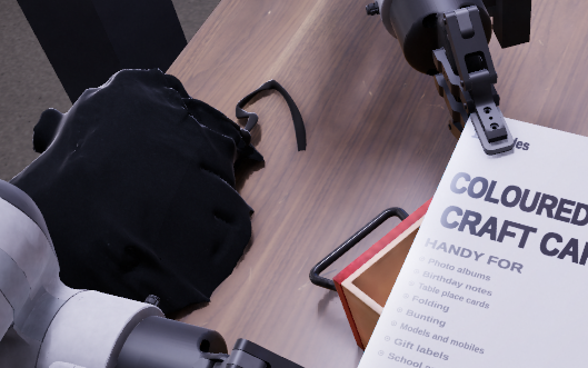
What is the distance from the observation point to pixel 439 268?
619 mm

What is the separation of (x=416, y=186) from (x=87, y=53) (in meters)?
0.672

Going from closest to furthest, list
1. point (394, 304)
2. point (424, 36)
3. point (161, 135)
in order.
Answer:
1. point (394, 304)
2. point (424, 36)
3. point (161, 135)

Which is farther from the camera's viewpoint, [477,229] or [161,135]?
[161,135]

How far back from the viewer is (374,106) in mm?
937

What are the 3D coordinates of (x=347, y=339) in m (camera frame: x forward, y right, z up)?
(0.771, 0.044, -0.129)

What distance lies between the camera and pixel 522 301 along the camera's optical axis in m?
0.593

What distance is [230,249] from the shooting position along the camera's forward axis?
2.751ft

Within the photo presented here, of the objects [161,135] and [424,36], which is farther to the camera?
[161,135]

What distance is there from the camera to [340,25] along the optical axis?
3.357 ft

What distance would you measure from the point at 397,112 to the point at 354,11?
0.534 ft

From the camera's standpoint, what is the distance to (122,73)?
0.869 metres

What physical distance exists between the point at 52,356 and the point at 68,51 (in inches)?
34.24

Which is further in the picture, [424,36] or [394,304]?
[424,36]

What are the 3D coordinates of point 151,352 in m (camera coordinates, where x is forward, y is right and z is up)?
(0.580, -0.087, -0.104)

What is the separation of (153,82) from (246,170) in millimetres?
119

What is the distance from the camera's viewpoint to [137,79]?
87.0 centimetres

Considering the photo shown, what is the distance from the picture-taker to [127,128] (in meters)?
0.834

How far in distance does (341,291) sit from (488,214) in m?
0.134

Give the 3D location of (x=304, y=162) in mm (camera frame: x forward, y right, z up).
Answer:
(906, 10, 20)

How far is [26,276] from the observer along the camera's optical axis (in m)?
0.571

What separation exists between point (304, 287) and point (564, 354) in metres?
0.294

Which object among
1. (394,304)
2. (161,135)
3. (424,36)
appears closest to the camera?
(394,304)
